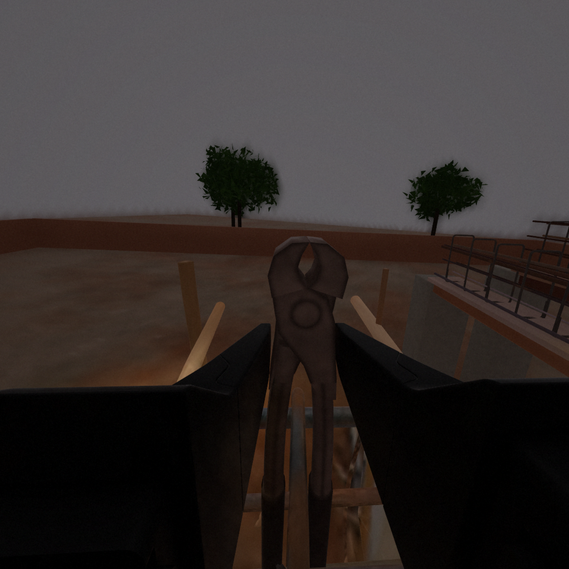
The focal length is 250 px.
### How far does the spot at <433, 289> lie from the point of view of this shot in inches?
53.1

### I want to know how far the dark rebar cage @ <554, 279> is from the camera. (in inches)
28.9

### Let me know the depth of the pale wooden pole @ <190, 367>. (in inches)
37.2

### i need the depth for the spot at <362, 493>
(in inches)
7.0

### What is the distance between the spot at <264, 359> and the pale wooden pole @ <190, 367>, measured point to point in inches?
37.8

